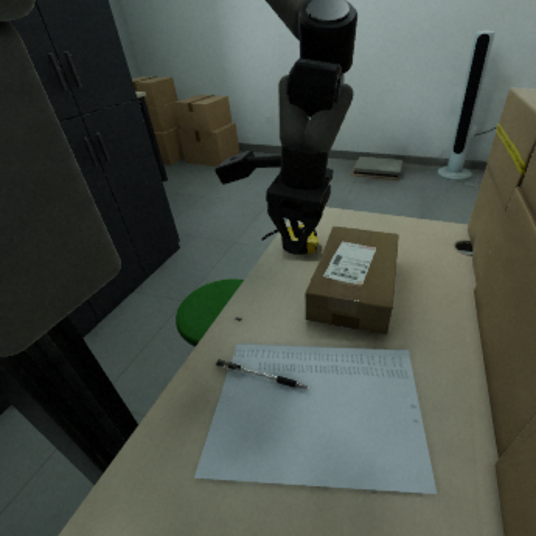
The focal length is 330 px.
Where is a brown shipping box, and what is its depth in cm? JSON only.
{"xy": [331, 299], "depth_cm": 57.9}
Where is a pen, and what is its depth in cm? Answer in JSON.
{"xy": [263, 375], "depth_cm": 52.0}
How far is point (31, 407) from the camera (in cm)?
52.5
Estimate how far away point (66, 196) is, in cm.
35.4
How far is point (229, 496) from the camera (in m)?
0.40
